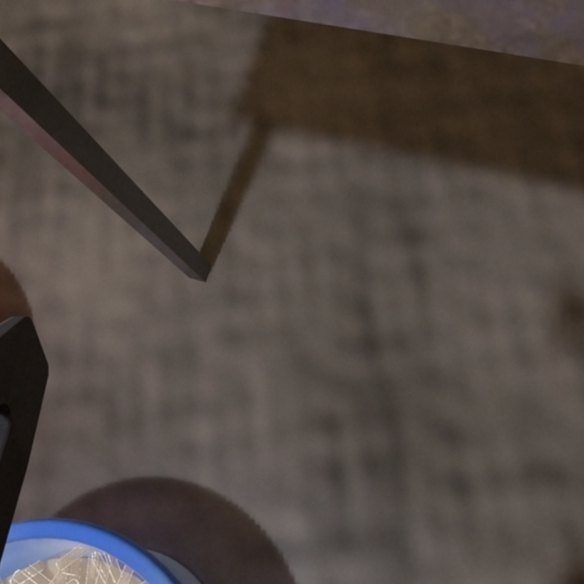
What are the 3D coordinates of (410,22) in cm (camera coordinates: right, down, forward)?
(5.1, -11.7, 24.8)

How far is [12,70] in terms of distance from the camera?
0.57 meters

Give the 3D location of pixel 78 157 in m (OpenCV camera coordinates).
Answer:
(-0.259, -0.164, 0.709)

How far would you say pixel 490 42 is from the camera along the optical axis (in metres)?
0.24

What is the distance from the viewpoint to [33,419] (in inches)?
4.11

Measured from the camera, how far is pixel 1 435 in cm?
9.5

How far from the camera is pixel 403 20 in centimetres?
24.8

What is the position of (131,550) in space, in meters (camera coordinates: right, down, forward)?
(-0.215, 0.344, 0.811)

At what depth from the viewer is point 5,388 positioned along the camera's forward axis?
0.09 m

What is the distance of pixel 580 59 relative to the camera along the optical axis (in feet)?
0.79

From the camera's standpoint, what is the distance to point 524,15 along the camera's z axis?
0.23 metres

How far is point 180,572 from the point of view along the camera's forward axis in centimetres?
101.4
